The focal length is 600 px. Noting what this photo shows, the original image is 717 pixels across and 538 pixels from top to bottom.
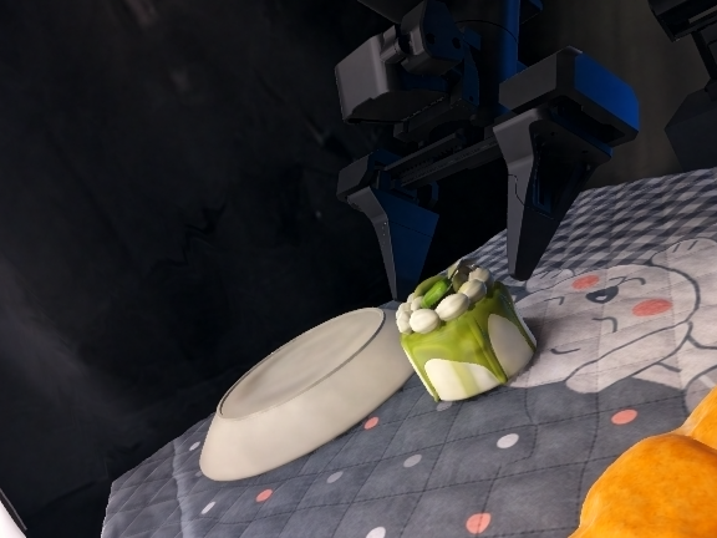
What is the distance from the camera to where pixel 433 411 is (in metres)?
0.319

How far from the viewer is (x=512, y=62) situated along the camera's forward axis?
13.95 inches

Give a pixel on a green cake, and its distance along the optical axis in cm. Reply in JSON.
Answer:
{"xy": [462, 345], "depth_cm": 29.8}

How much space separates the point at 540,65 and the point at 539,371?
146 mm

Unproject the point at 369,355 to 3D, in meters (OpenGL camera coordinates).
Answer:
(0.007, -0.055, -0.384)

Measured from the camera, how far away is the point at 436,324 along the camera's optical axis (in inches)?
11.92

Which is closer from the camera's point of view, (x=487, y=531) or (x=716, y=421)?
(x=716, y=421)

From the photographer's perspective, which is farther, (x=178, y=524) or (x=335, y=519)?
(x=178, y=524)

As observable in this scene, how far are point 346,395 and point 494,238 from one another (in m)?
0.284

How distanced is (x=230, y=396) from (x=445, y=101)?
0.266 m

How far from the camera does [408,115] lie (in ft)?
1.151

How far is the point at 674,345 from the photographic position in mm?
259

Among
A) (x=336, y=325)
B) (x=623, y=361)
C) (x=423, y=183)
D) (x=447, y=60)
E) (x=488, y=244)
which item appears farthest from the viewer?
(x=488, y=244)

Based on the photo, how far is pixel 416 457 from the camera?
0.282 metres

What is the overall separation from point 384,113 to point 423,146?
3.9 centimetres

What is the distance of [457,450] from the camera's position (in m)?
0.270

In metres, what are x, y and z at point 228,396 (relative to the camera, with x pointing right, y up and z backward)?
(-0.100, -0.098, -0.456)

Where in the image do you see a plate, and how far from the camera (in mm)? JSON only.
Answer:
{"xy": [354, 360], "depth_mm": 381}

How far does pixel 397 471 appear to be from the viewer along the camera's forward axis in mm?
279
